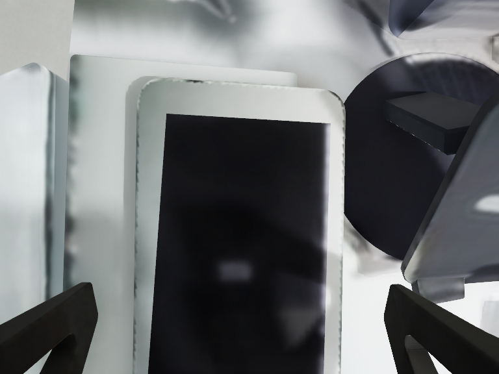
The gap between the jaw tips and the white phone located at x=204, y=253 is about 1.9 centimeters.
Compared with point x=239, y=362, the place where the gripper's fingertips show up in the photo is higher.
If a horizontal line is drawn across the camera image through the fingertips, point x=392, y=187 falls above it.
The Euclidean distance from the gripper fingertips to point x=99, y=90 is 8.7 centimeters.
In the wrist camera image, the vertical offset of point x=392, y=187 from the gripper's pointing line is 1.2 centimeters up.
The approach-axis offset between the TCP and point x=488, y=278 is 2.3 centimeters.
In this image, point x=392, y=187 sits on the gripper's right.
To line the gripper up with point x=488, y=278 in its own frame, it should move 9.3 centimeters right and 1.1 centimeters down.
